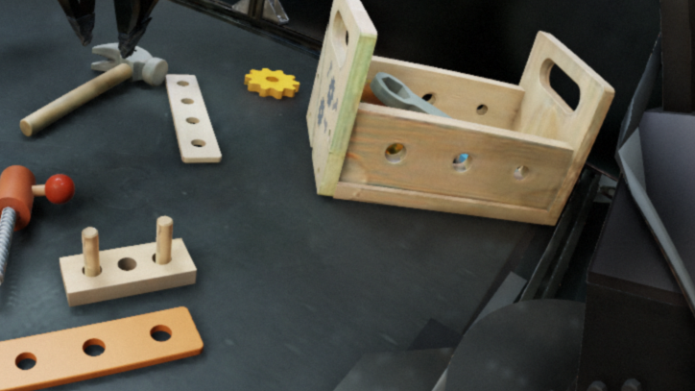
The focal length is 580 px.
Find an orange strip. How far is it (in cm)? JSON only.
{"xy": [132, 332], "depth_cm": 28.2}
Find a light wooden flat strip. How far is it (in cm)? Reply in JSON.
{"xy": [186, 132], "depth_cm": 45.1}
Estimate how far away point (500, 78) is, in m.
0.569
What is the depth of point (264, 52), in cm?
64.0
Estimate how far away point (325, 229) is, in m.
0.396
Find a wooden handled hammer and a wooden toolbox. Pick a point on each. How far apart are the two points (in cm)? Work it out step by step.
Wooden handled hammer: at (52, 111), depth ~ 42.2 cm
Wooden toolbox: at (549, 124), depth ~ 46.2 cm
Gap in the image plane ~ 41.0 cm
Depth gap = 46.2 - 42.2 = 4.0 cm
Straight-line distance = sqrt(gap in the image plane**2 + depth gap**2) = sqrt(41.0**2 + 4.0**2) = 41.2 cm
